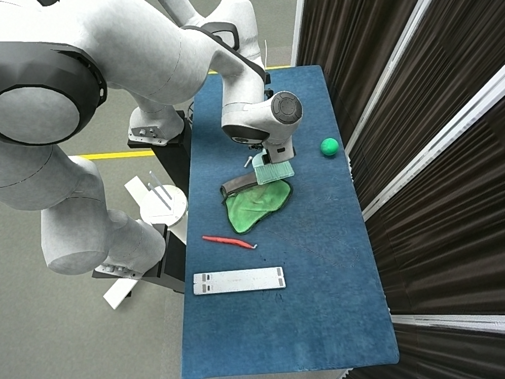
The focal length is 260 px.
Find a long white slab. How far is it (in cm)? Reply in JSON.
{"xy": [228, 283], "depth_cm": 77.3}
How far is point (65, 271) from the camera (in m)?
0.453
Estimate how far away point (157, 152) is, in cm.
108.2
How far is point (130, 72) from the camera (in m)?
0.313
